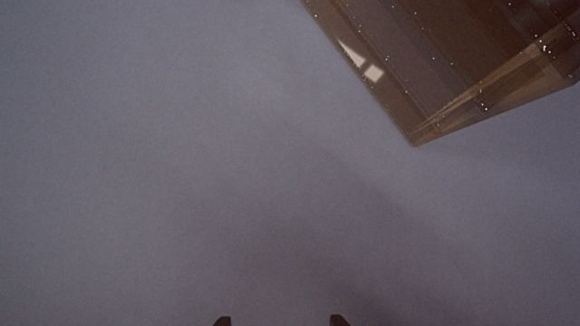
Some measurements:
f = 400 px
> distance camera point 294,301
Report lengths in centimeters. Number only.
18.6
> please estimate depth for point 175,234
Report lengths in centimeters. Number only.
18.7
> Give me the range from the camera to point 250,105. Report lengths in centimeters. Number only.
19.9
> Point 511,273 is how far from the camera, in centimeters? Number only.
19.3
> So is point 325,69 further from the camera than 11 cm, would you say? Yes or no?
yes
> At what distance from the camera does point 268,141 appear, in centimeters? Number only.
19.6
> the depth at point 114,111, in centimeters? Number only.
19.4
